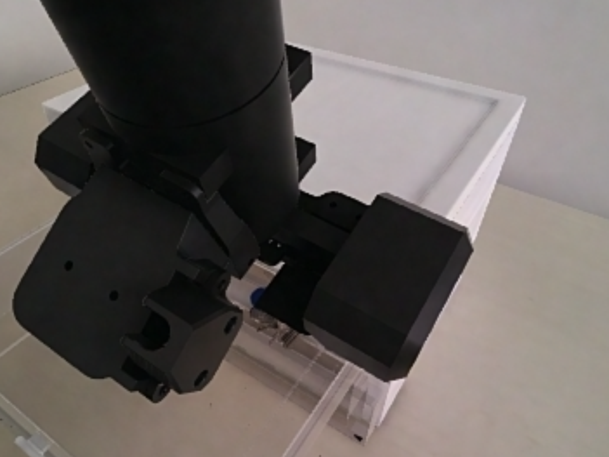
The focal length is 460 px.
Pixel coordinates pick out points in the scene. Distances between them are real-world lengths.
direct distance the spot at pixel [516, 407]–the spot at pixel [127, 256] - 435 millimeters.
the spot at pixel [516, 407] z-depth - 446 millimeters.
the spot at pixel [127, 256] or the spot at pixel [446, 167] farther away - The spot at pixel [446, 167].
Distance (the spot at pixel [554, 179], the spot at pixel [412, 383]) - 410 millimeters.
